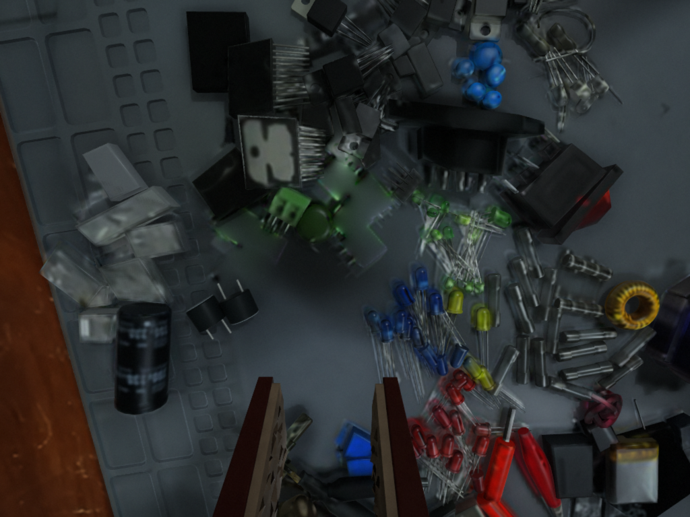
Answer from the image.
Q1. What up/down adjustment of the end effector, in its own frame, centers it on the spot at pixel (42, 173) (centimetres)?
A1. up 4.0

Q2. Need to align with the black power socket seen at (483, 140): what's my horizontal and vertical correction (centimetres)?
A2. right 5.1 and up 5.5

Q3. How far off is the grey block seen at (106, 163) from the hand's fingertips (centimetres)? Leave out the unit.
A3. 11.5

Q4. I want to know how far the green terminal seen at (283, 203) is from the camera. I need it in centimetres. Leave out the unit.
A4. 14.4

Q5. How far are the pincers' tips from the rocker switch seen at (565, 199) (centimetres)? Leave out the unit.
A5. 11.0

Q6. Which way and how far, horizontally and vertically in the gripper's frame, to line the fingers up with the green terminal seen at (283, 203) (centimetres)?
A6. left 1.8 and up 3.2

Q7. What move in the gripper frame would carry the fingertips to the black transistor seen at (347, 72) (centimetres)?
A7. right 0.5, up 7.4 and forward 8.0

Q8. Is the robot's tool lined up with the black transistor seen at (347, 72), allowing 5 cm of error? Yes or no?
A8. no

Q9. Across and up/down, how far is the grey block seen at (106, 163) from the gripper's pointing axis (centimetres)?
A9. left 8.0 and up 4.6

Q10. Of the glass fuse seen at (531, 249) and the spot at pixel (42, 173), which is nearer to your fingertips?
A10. glass fuse seen at (531, 249)

